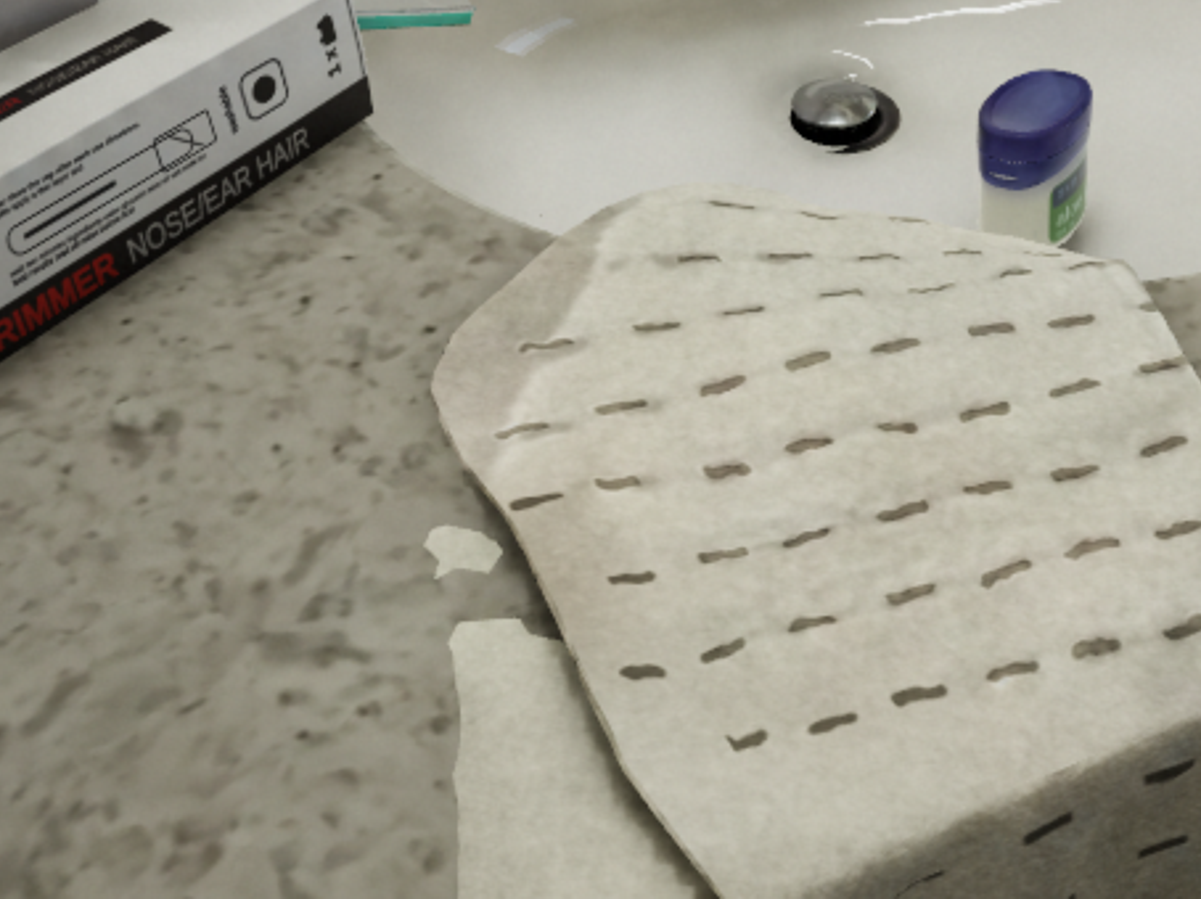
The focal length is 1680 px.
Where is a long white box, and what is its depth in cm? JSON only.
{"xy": [212, 125], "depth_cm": 40.0}
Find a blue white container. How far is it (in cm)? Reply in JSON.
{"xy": [1014, 128], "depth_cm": 57.2}
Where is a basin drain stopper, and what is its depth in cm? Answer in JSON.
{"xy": [826, 117], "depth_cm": 69.3}
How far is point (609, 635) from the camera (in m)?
0.308
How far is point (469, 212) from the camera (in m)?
0.415
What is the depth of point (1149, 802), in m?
0.307
